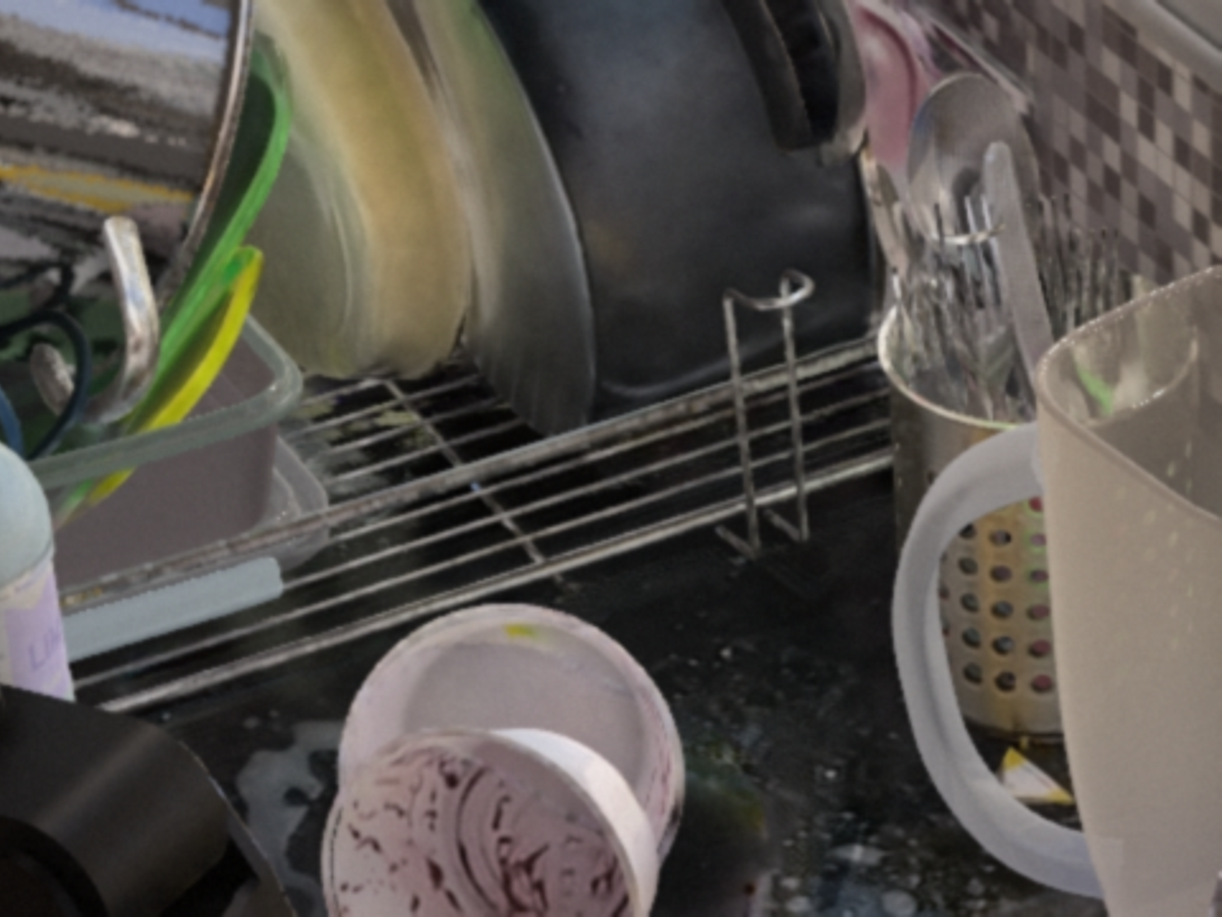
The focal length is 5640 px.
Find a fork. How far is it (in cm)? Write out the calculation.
Position in the image: (989, 332)
Edges: (949, 316), (1010, 306)
Size in the image = sqrt((1010 - 949)^2 + (316 - 306)^2) = 62 px
True size ≈ 2.2 cm
Depth = focal length * true size / size in the image = 5640 * 2.2 / 62 = 200.1 cm
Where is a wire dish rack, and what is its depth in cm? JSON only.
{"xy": [693, 518], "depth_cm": 206.4}
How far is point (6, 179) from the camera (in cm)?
193.2
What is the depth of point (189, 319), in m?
1.988
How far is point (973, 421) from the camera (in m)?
1.938
